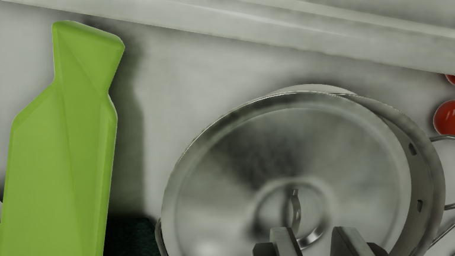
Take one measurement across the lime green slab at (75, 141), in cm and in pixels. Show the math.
Physical span ≈ 4.0 cm
Edge pixels: (10, 135), (114, 146)
Apparent span = √((114 - 10)² + (146 - 135)²) = 105 px
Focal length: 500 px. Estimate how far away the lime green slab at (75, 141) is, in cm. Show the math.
Depth = focal length × physical span / apparent span = 500 × 4.0 / 105 = 19.0 cm
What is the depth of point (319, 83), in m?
0.22
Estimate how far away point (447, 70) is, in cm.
18.9
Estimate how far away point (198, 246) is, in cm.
19.4
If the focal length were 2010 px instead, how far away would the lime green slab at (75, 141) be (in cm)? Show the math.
Depth = focal length × physical span / apparent span = 2010 × 4.0 / 105 = 76.6 cm
